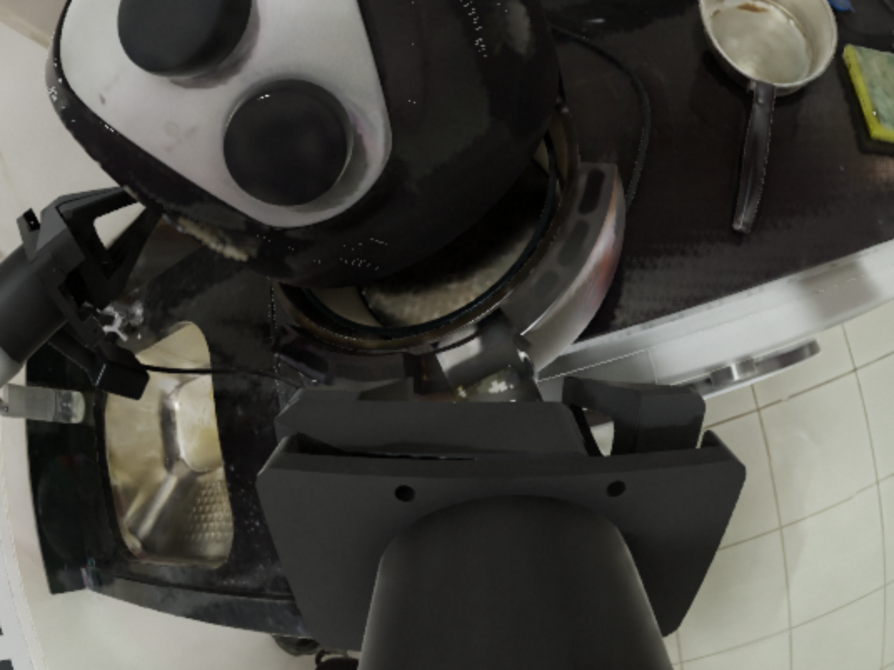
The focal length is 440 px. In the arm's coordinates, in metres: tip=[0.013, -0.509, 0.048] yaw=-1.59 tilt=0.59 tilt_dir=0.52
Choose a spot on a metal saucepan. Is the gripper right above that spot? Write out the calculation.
Metal saucepan: at (776, 24)
Going straight down, the gripper lands at: (508, 394)
Offset right in the image ≈ 0.252 m
Offset up in the image ≈ 0.323 m
Image right, in the arm's axes = (cos(yaw), sin(yaw)) = (cos(-1.59), sin(-1.59)) = (-0.019, -1.000)
Image up, in the arm's axes = (-sin(yaw), cos(yaw)) = (1.000, -0.019)
Move = offset right * image right + offset up * image up = 0.252 * (-0.019, -1.000) + 0.323 * (1.000, -0.019) = (0.318, -0.258) m
Goal = tip + move = (0.013, -0.509) + (0.318, -0.258) = (0.331, -0.767) m
Length of the move = sqrt(0.318^2 + (-0.258)^2) = 0.409 m
Lined up (within 0.02 m)? 0.409 >= 0.02, so no
